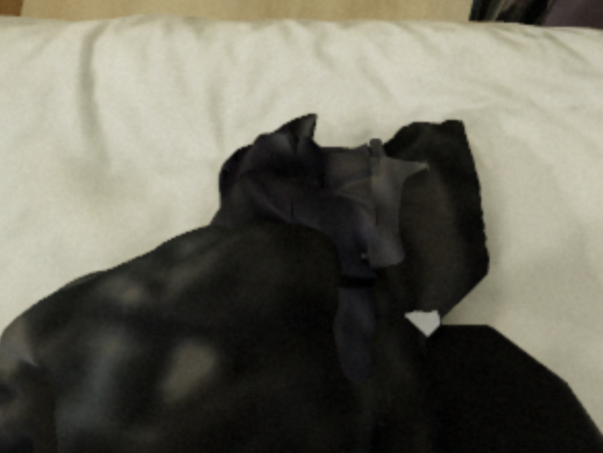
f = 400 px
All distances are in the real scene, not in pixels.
- Estimate the distance that separates the spot at <3, 451> and the spot at <73, 269>.
- ~17.7 cm
- Estimate the distance that separates the spot at <381, 44> and the spot at <585, 253>.
- ~20.4 cm
- Estimate the distance that separates the spot at <277, 435> and the spot at <277, 238>.
- ~7.7 cm
- How far is the spot at <428, 50> from where the picture was taken?
- ~28.9 cm
